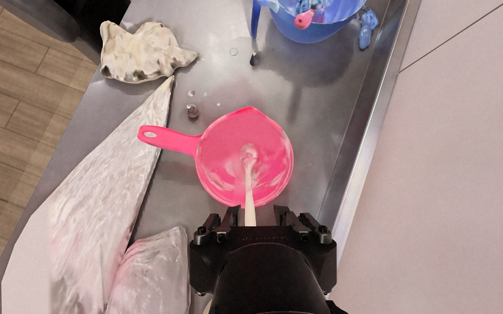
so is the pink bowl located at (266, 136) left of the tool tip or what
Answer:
Nope
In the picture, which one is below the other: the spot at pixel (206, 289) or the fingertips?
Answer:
The spot at pixel (206, 289)
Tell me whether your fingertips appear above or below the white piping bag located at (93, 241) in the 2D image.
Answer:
Above
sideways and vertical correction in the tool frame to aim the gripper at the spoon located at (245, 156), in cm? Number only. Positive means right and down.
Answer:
(-2, -7)
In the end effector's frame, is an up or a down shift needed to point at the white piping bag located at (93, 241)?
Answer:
down
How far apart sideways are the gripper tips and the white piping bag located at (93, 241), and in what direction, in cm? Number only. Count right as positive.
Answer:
-30
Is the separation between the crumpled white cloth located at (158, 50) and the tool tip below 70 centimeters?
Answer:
Yep
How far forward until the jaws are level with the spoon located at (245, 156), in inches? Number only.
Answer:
5
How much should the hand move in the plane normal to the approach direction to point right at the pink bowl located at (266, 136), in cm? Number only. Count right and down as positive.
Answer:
(2, -11)
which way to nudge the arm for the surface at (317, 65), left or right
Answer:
right
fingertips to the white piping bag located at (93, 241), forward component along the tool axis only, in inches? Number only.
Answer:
4
